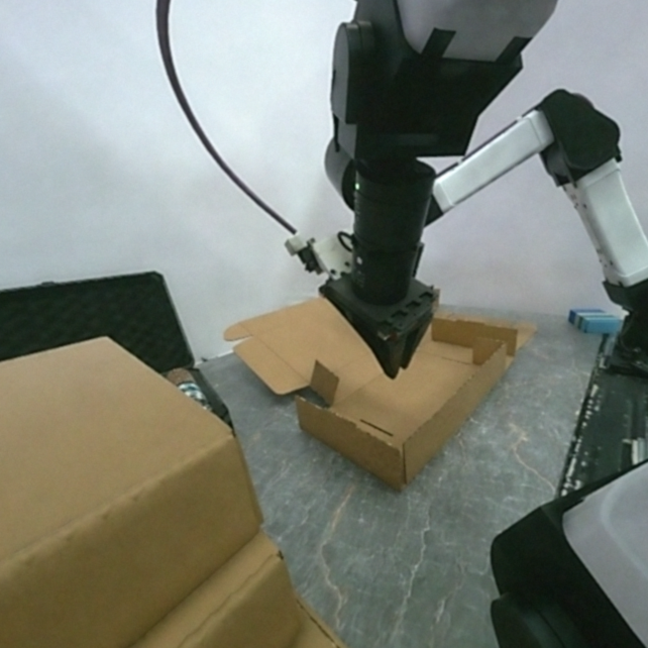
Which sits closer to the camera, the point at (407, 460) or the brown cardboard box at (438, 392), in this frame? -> point at (407, 460)
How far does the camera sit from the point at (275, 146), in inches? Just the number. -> 32.7
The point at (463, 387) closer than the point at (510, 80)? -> no
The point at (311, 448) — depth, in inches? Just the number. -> 14.6
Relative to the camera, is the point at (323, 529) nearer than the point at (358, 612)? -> no
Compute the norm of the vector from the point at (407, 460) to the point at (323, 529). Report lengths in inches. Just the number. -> 4.2
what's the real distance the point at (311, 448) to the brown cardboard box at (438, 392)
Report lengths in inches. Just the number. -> 9.0
